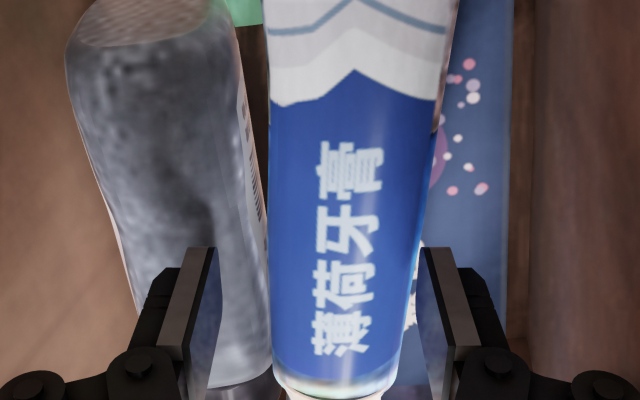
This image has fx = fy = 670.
Operator: How far ahead of the fingertips is the point at 460,154, measured along the gripper's pointing direction? (in millimeters)
Robot: 35mm along the approach axis.
Operator: Which direction and how far sideways to align the fingertips with the point at 268,54? (in millimeters)
Robot: Should be 12mm to the left.
Operator: Quick one: lateral offset from the jaws to the point at 487,60? (in millimeters)
Robot: Probably 43mm to the right.
Operator: Checking: how far is the point at 268,54 from my camera right now? (in millimeters)
Robot: The depth is 162mm.
Operator: What depth does the camera see the point at 487,60 at? (in millimeters)
Robot: Roughly 173mm from the viewpoint.
